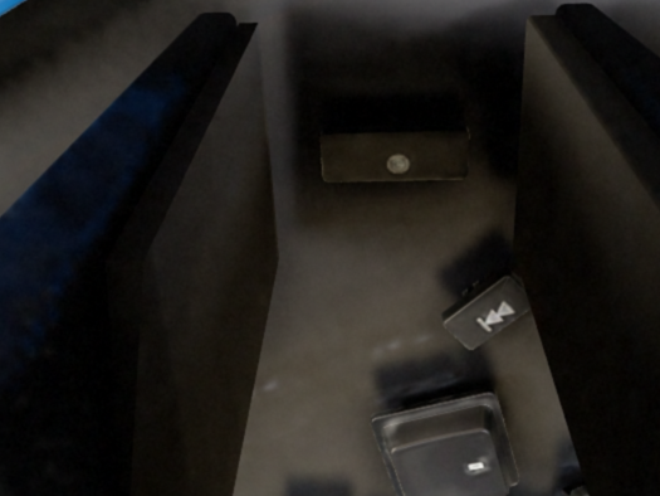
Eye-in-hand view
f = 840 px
The distance from the camera to the small dark block located at (445, 142) is ten centimetres.
The distance from the camera to the spot at (563, 373) is seven centimetres.
The distance from the camera to the spot at (258, 290) is eight centimetres.
The distance from the camera to the spot at (568, 27) is eight centimetres.
The distance from the camera to the spot at (451, 340) is twelve centimetres.
